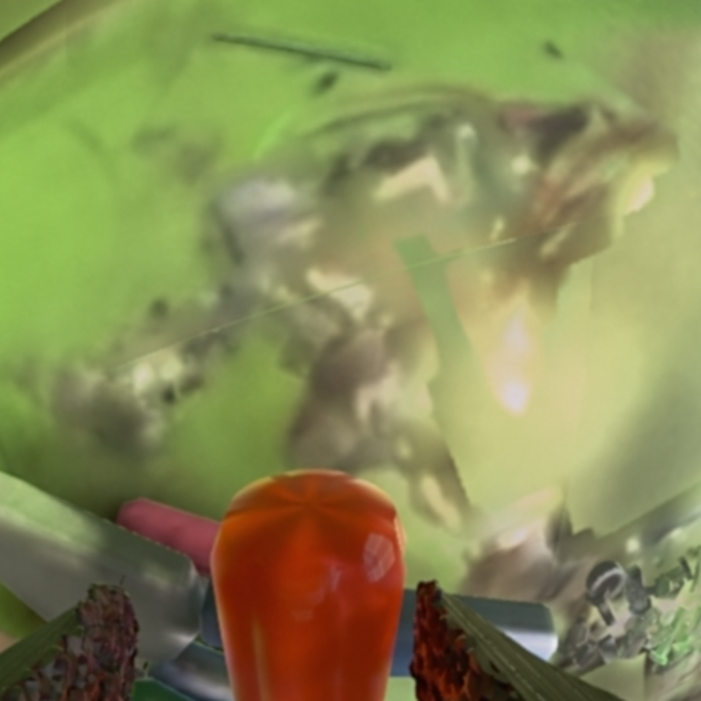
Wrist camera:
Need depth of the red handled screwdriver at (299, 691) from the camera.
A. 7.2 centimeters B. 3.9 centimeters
A

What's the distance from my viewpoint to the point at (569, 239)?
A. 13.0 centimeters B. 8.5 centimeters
A

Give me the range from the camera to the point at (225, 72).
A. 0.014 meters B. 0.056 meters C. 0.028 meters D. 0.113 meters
D

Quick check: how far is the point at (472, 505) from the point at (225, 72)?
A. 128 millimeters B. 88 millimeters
A

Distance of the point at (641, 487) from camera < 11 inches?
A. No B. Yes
B

